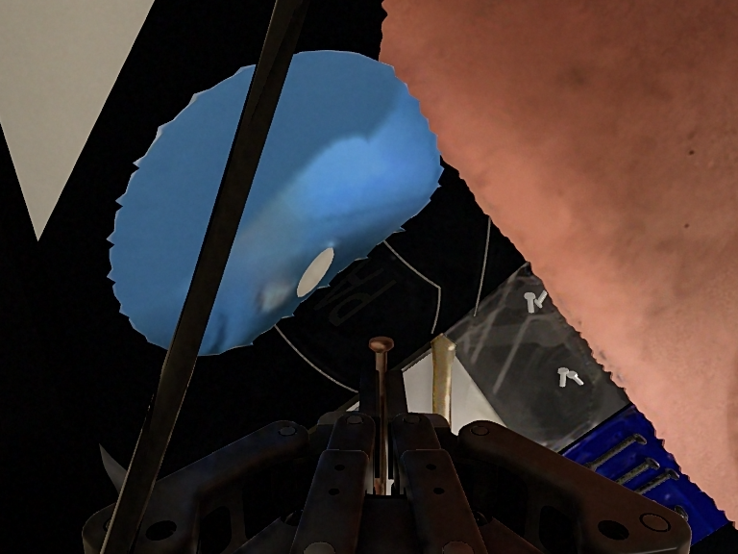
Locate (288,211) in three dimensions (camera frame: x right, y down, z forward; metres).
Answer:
(-0.027, -0.022, 0.181)

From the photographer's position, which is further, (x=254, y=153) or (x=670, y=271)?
(x=670, y=271)

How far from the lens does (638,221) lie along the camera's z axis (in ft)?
0.65

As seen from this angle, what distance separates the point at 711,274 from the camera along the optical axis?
0.661ft

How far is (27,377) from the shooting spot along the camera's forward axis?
0.21 metres

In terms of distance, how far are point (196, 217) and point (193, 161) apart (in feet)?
0.06

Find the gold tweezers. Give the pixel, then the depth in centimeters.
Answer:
[443, 385], 20.5 centimeters

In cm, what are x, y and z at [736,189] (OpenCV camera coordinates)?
(13.5, -3.2, 19.5)

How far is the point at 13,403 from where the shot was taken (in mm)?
216

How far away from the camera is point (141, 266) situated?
0.19 m

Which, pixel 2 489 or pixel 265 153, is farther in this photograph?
pixel 2 489

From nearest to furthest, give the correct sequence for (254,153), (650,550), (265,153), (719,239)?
(254,153) → (650,550) → (265,153) → (719,239)

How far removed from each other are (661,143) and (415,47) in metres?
0.10

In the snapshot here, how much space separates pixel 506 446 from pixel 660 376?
4.17 inches

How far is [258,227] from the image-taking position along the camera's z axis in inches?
7.19

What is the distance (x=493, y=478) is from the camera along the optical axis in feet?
0.48

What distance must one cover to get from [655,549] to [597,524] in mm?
11

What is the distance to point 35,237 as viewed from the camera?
0.664ft
